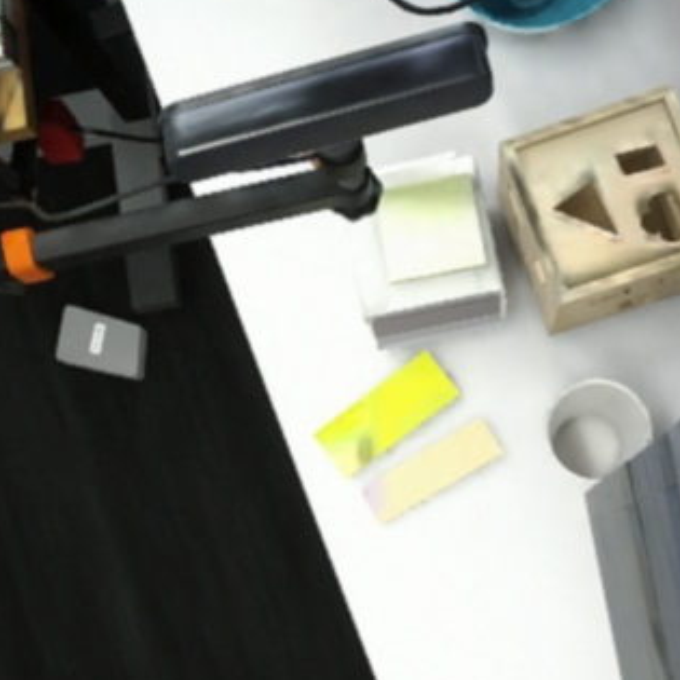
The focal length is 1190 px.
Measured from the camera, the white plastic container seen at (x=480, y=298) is ninety-six centimetres away.
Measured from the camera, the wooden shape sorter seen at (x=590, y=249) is ninety-five centimetres away.
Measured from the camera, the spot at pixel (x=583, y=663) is one hundred two centimetres away.
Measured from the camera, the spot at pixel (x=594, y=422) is one hundred six centimetres away.
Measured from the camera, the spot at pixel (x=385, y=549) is one hundred six centimetres away.
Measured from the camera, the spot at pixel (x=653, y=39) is one hundred twelve centimetres away.
